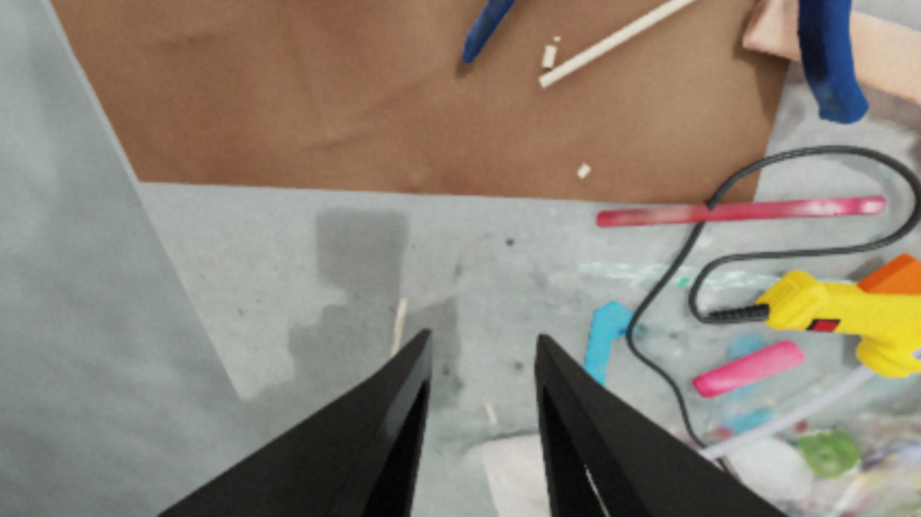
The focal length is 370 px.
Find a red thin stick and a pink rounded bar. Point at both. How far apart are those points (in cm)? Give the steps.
Red thin stick: pixel (861, 207), depth ~ 18.5 cm
Pink rounded bar: pixel (724, 379), depth ~ 23.5 cm
Gap across the image ~ 11.1 cm
Depth gap = 23.5 - 18.5 = 5.0 cm
Straight-line distance = sqrt(gap across the image**2 + depth gap**2) = sqrt(11.1**2 + 5.0**2) = 12.2 cm
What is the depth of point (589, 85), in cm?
17.1
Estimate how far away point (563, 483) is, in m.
0.086
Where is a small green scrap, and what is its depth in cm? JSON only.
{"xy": [830, 465], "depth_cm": 26.9}
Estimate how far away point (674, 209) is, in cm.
19.2
